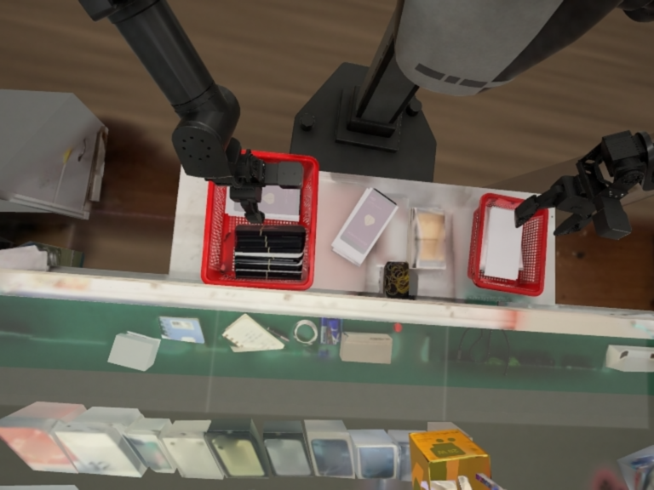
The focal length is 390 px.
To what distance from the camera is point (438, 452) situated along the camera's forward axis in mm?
545

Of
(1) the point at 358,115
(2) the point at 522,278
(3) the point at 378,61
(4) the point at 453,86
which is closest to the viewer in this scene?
(4) the point at 453,86

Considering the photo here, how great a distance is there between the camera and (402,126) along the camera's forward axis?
1544mm

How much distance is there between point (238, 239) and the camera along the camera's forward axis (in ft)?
2.888

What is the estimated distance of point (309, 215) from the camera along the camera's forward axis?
0.904 m

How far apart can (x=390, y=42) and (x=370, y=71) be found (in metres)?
0.228

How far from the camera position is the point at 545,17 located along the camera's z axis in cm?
51.7

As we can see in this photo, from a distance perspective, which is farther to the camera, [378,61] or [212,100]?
[378,61]

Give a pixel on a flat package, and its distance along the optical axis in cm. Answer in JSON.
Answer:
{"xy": [376, 216], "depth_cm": 97.6}

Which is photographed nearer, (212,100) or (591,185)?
(212,100)

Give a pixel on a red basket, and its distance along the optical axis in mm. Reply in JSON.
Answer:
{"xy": [519, 283], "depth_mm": 1033}

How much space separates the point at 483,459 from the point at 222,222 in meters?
0.720

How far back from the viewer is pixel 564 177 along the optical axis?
2.546 feet

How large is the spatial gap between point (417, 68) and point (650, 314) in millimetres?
1006

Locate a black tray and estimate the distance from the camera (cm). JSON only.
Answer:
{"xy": [393, 287], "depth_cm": 97.8}

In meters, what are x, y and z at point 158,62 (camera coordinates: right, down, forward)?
(-0.225, -0.244, 0.515)

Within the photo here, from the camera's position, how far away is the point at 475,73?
66.3cm

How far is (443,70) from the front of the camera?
671mm

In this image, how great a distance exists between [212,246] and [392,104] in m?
0.781

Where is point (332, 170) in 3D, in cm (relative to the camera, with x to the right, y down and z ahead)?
(2.1, -28.7, 148.3)
